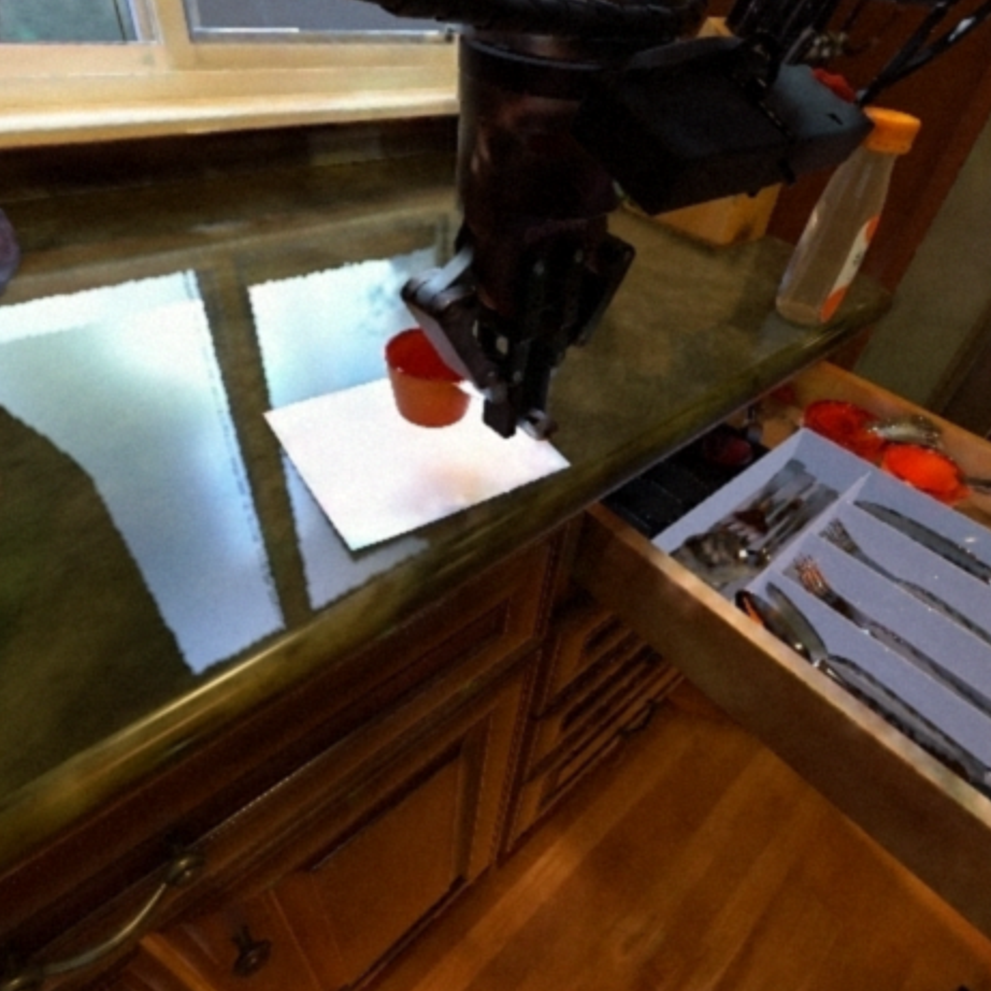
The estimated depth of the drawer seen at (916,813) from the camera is 40.0 centimeters.
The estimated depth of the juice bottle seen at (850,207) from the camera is 56.2 centimeters.
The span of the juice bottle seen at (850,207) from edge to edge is 5.7 centimeters.
